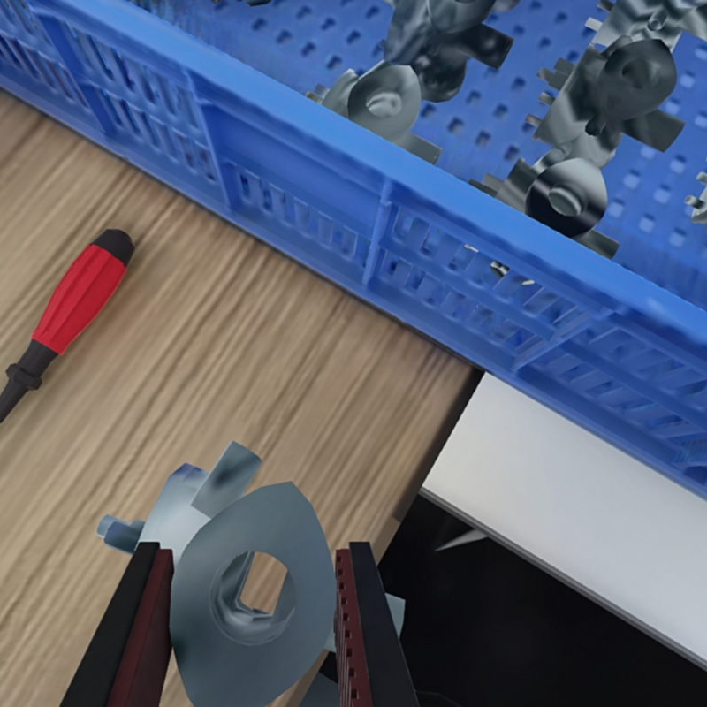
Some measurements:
the red handled screwdriver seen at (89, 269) fingertip range: 24.2 centimeters
